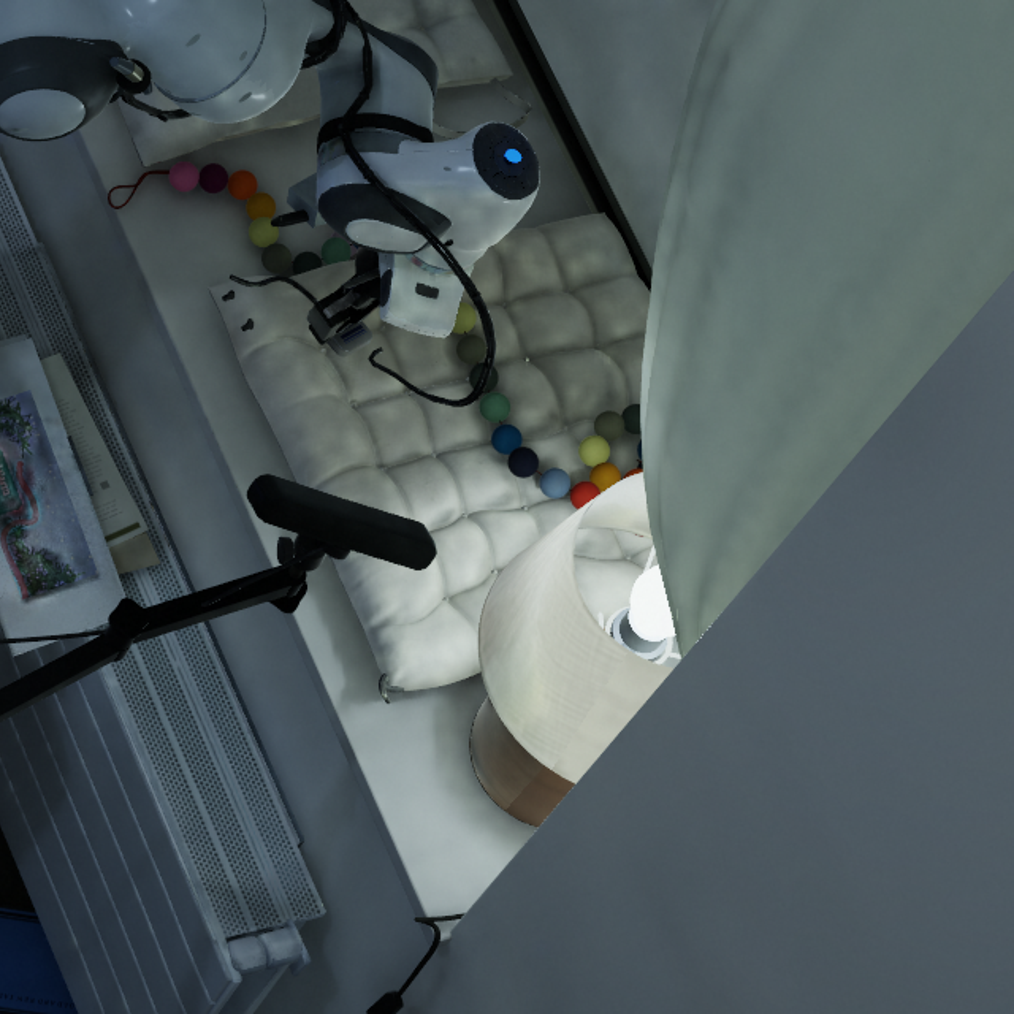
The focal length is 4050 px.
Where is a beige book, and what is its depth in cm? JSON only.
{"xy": [130, 545], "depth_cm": 386.1}
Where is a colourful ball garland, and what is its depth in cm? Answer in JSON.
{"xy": [490, 407], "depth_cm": 373.9}
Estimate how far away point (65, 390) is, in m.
3.909
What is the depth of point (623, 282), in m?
3.859
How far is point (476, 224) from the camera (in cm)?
339.3
